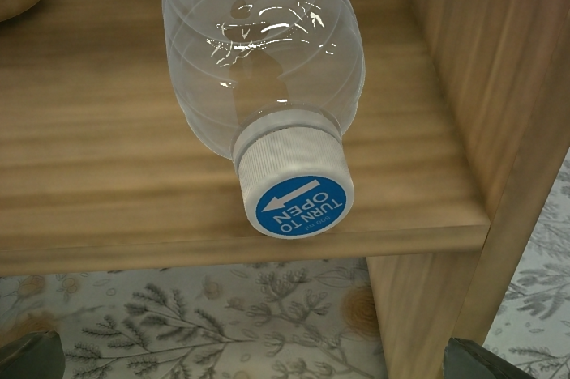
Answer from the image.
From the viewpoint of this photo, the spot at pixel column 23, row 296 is 44.9 centimeters away.
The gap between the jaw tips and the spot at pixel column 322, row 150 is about 5.0 centimeters.
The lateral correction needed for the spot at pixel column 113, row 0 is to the left.
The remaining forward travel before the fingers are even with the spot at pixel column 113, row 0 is 19.4 centimeters.
